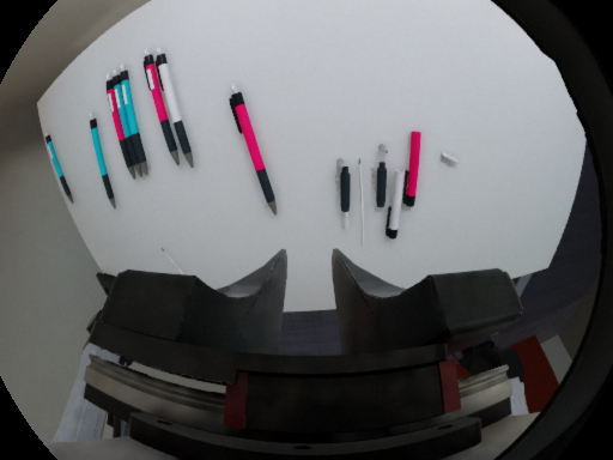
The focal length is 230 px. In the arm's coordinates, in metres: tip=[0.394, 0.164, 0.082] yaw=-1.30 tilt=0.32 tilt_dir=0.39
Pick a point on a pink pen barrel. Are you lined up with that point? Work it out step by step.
Pink pen barrel: at (412, 186)
Spot straight below the gripper: (313, 184)
Gap right in the picture ≈ 0.102 m
Gap up in the picture ≈ 0.005 m
Picture right, in the arm's axes = (cos(yaw), sin(yaw)) = (cos(-1.30), sin(-1.30)) = (0.267, -0.964)
Picture up, in the arm's axes = (-sin(yaw), cos(yaw)) = (0.964, 0.267)
Move = gap right × picture right + gap up × picture up = 0.102 × (0.267, -0.964) + 0.005 × (0.964, 0.267) = (0.032, -0.097) m
New position = tip + move = (0.394, 0.164) + (0.032, -0.097) = (0.426, 0.067) m
Distance to move = √(0.032² + (-0.097)²) = 0.102 m
Lined up (within 0.02 m)? 0.102 ≥ 0.02, so no
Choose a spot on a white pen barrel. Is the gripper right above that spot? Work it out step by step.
White pen barrel: at (396, 209)
Spot straight below the gripper: (313, 184)
Gap right in the picture ≈ 0.088 m
Gap up in the picture ≈ -0.021 m
Picture right, in the arm's axes = (cos(yaw), sin(yaw)) = (cos(-1.30), sin(-1.30)) = (0.267, -0.964)
Picture up, in the arm's axes = (-sin(yaw), cos(yaw)) = (0.964, 0.267)
Move = gap right × picture right + gap up × picture up = 0.088 × (0.267, -0.964) + (-0.021) × (0.964, 0.267) = (0.003, -0.090) m
New position = tip + move = (0.394, 0.164) + (0.003, -0.090) = (0.397, 0.074) m
Distance to move = √(0.003² + (-0.090)²) = 0.090 m
Lined up (within 0.02 m)? 0.090 ≥ 0.02, so no
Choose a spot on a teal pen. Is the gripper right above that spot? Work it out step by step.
Teal pen: at (113, 200)
Spot straight below the gripper: (313, 184)
Gap right in the picture ≈ -0.279 m
Gap up in the picture ≈ -0.009 m
Picture right, in the arm's axes = (cos(yaw), sin(yaw)) = (cos(-1.30), sin(-1.30)) = (0.267, -0.964)
Picture up, in the arm's axes = (-sin(yaw), cos(yaw)) = (0.964, 0.267)
Move = gap right × picture right + gap up × picture up = -0.279 × (0.267, -0.964) + (-0.009) × (0.964, 0.267) = (-0.083, 0.267) m
New position = tip + move = (0.394, 0.164) + (-0.083, 0.267) = (0.311, 0.431) m
Distance to move = √((-0.083)² + 0.267²) = 0.280 m
Lined up (within 0.02 m)? 0.280 ≥ 0.02, so no
